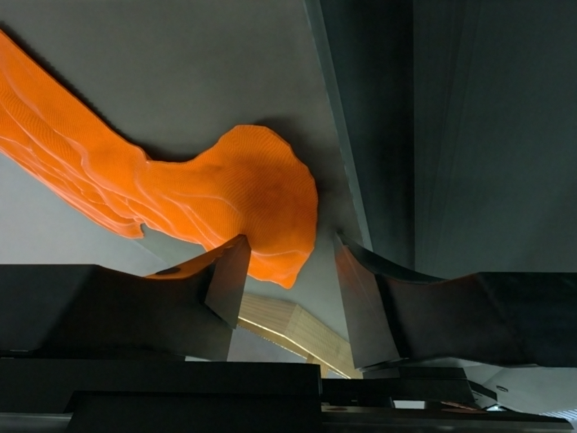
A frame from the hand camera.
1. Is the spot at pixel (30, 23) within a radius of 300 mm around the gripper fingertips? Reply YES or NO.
YES.
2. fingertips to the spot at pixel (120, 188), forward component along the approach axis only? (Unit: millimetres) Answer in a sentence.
The spot at pixel (120, 188) is 60 mm ahead.
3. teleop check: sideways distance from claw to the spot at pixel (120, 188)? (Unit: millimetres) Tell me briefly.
Something like 161 mm left.
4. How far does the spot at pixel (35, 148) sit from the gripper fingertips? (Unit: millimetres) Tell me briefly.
302 mm, roughly.
